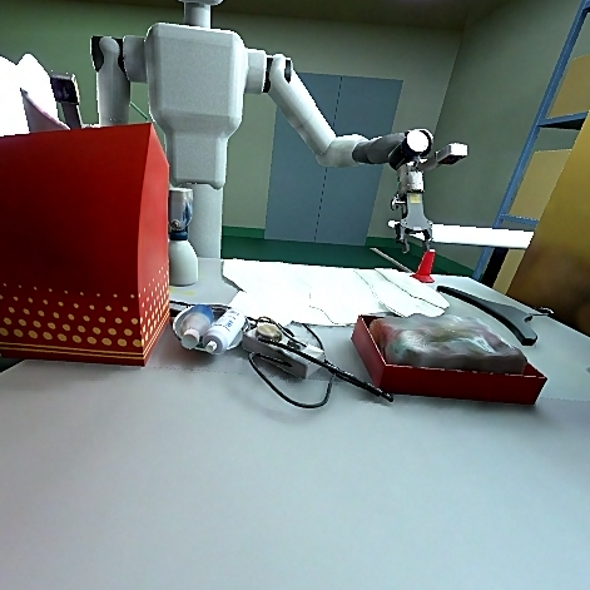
What depth does the camera see the red tray box at (495,383) at?
A) 0.863m
B) 0.455m
=> B
What depth does the camera see the red gift bag at (19,198) at?
A) 0.651m
B) 0.309m
=> B
What depth does the camera see the plastic bag at (400,333) at?
A) 0.254m
B) 1.664m
C) 0.889m
D) 0.475m
=> D
